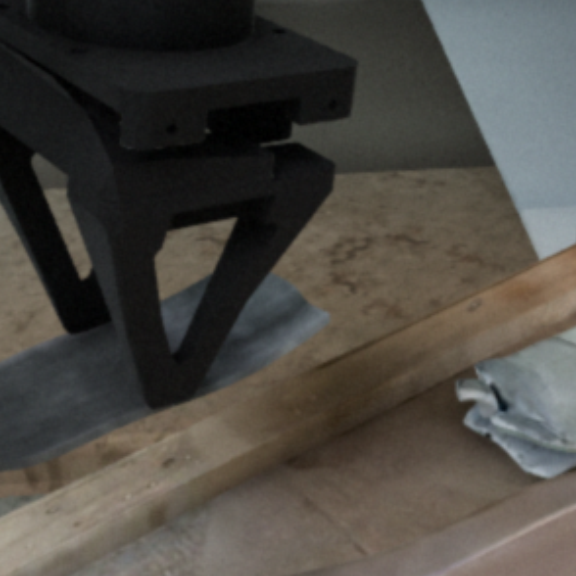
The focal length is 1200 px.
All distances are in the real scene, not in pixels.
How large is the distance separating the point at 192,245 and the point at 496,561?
184.8 cm

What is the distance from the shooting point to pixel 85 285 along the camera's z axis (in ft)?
1.175

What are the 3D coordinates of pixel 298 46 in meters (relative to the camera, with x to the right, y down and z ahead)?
(0.003, -0.060, 0.296)

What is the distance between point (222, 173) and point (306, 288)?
1763 millimetres

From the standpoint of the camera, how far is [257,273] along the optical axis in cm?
31.7

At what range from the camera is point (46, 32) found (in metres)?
0.284

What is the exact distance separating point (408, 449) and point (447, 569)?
0.211 metres

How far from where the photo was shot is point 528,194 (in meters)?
2.268

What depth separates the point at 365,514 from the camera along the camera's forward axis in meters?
0.517

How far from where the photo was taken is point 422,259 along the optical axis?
2.114 m

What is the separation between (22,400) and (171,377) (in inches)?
1.82

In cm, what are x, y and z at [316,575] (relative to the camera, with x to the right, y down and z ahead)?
(0.8, 7.7, 32.4)

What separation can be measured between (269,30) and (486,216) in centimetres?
197.1

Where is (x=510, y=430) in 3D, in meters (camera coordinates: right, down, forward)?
(0.097, 0.062, 0.523)

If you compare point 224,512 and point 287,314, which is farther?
point 224,512

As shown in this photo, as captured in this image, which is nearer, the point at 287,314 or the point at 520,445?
the point at 287,314

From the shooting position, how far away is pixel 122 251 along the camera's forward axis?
277 mm

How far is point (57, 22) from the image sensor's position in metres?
0.281

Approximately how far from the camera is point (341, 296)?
201.9 centimetres

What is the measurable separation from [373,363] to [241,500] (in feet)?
0.323
